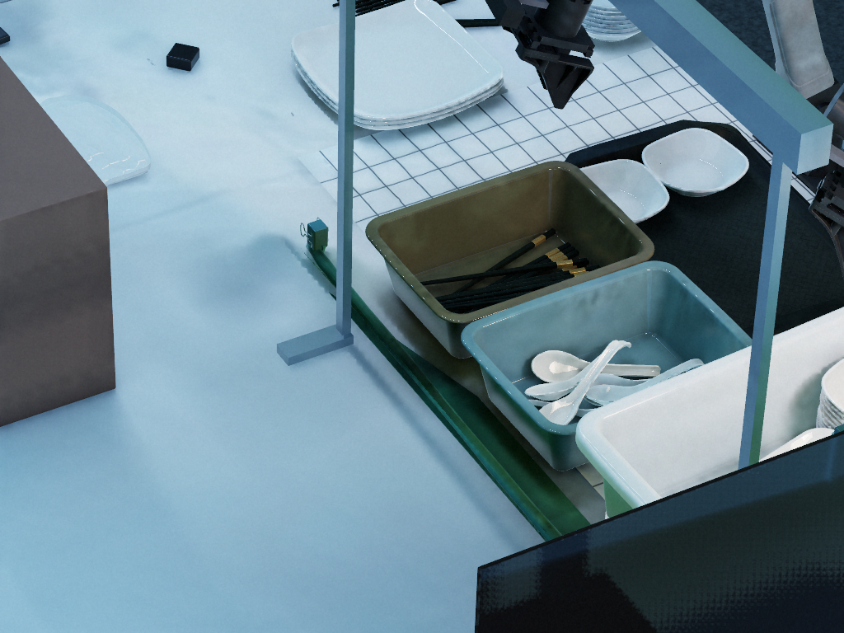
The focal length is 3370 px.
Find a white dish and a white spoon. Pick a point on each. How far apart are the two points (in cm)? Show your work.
White dish: at (705, 168), depth ≈ 438.6 cm
White spoon: at (567, 405), depth ≈ 398.7 cm
Difference across the image ≈ 35.7 cm
Depth difference = 438.6 - 398.7 = 39.9 cm
Total distance = √(difference across the image² + depth difference²) = √(35.7² + 39.9²) = 53.5 cm
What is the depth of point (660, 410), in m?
3.823
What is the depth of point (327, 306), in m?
4.159
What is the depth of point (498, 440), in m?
3.964
